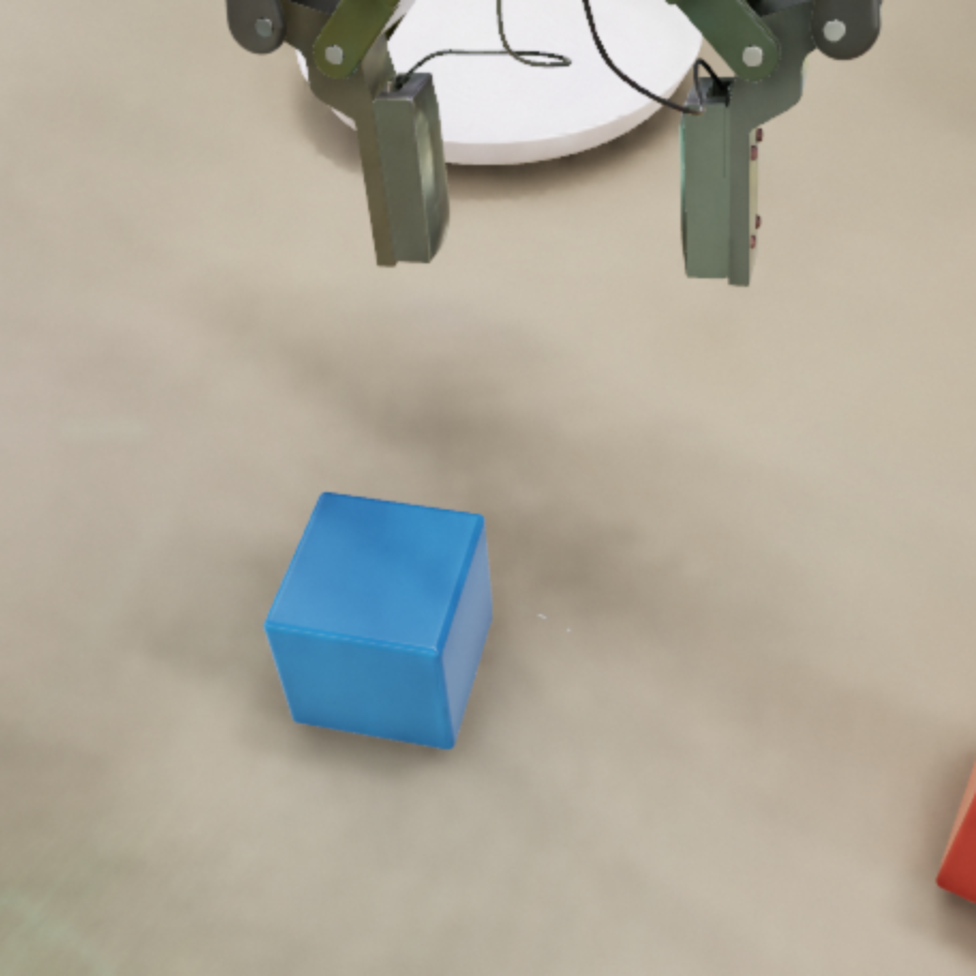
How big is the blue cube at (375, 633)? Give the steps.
Real size ≈ 6.7 cm
Edge pixels: (357, 733), (399, 503)
Size in pixels = √((399 − 357)² + (733 − 503)²) = 234 px
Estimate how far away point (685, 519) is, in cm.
42.0
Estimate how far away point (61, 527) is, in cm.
42.6
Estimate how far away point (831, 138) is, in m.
0.562
